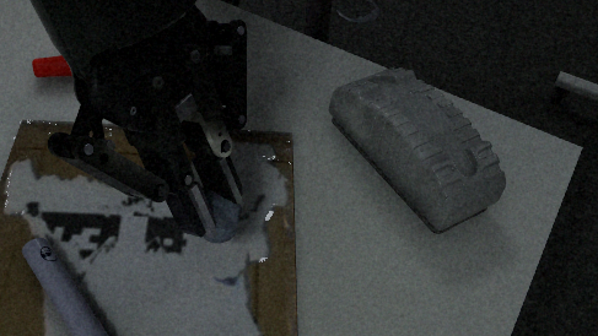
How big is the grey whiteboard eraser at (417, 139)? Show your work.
Actual size: about 13.4 cm
Endpoints: (361, 78), (483, 211)
Size in pixels = sqrt((483 - 361)^2 + (211 - 78)^2) = 180 px
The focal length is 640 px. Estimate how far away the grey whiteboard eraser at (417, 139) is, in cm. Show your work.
Distance = focal length * actual size / size in pixels = 640 * 13.4 / 180 = 47.6 cm
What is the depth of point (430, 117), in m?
0.457
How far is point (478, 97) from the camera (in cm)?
169.6
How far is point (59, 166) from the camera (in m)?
0.467
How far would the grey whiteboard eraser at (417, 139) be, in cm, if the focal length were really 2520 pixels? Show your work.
Distance = focal length * actual size / size in pixels = 2520 * 13.4 / 180 = 187.6 cm
